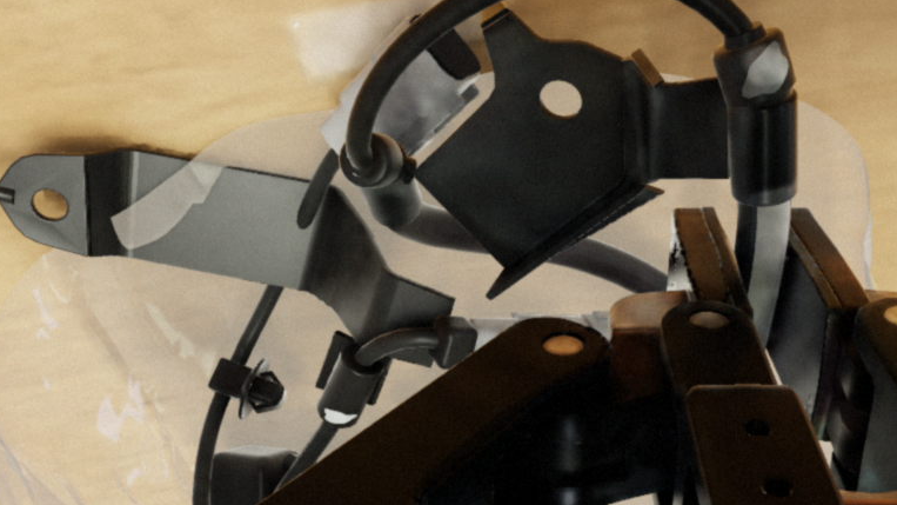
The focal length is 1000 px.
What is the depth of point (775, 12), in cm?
20.0
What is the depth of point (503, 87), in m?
0.16
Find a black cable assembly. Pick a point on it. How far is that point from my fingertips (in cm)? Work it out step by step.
Where the fingertips would meet: at (736, 264), depth: about 16.9 cm
Black cable assembly: at (554, 180), depth: about 16.9 cm
Forward = object depth - fingertip depth = 16.9 - 16.9 = 0.0 cm
Right of the fingertips: about -3.1 cm
Down from the fingertips: about -1.4 cm
Total distance = sqrt(forward^2 + right^2 + down^2) = sqrt(0.0^2 + (-3.1)^2 + (-1.4)^2) = 3.4 cm
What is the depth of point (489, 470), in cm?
10.4
